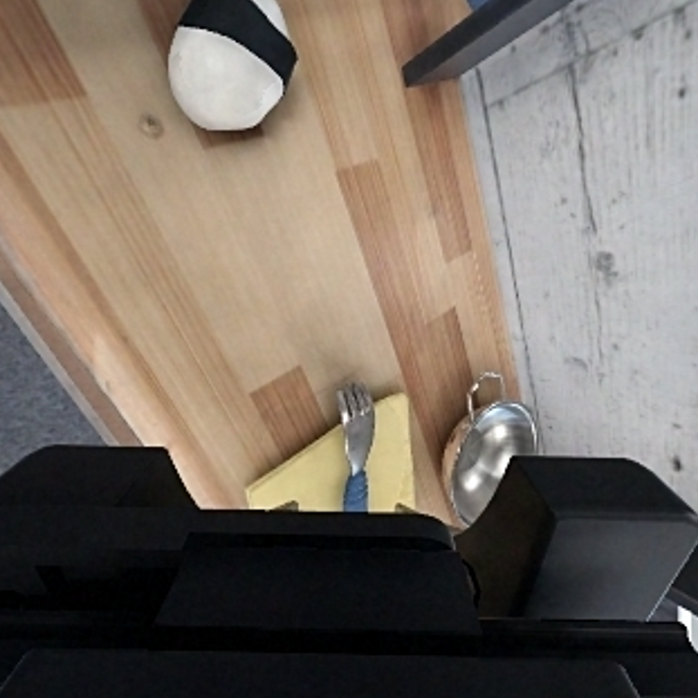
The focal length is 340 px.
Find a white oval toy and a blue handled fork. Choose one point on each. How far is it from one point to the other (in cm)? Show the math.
White oval toy: pixel (234, 88), depth ≈ 12.5 cm
Blue handled fork: pixel (357, 488), depth ≈ 19.2 cm
Difference across the image ≈ 18.2 cm
Depth difference = 19.2 - 12.5 = 6.7 cm
Distance = √(difference across the image² + depth difference²) = √(18.2² + 6.7²) = 19.4 cm
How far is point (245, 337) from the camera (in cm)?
16.6
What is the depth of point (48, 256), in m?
0.125
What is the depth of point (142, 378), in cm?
14.5
